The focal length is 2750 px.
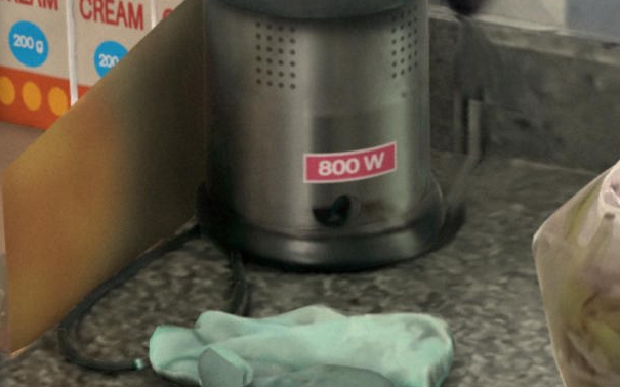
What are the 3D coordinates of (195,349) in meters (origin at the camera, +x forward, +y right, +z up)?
(1.467, -0.061, -0.083)

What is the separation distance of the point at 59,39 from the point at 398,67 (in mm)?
283

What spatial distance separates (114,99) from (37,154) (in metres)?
0.080

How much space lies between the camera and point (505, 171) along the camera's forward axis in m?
1.747

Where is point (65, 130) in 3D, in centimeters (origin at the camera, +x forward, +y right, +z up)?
(152.5, -13.6, 3.5)

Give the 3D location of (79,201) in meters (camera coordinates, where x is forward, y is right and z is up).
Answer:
(1.552, -0.130, -0.004)

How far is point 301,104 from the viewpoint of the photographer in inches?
62.05

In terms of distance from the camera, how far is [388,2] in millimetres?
1557

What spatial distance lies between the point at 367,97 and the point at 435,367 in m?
0.197

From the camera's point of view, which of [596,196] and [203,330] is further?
[203,330]

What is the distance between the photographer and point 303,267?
161.4 centimetres

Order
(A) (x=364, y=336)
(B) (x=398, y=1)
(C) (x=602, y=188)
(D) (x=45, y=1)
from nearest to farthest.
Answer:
(C) (x=602, y=188) < (A) (x=364, y=336) < (B) (x=398, y=1) < (D) (x=45, y=1)

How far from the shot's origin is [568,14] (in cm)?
172.4

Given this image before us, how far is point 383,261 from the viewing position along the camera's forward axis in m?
1.622

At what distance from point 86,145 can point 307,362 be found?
0.640 feet

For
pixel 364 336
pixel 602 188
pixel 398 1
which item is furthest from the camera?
pixel 398 1

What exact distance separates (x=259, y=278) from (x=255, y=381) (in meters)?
0.181

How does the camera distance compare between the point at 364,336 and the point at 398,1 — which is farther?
the point at 398,1

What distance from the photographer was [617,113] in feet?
5.619

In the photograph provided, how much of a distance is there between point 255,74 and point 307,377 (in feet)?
0.721

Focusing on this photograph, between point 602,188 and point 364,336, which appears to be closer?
point 602,188

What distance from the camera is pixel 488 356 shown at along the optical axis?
1516 millimetres

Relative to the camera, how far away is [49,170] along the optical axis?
1517 millimetres
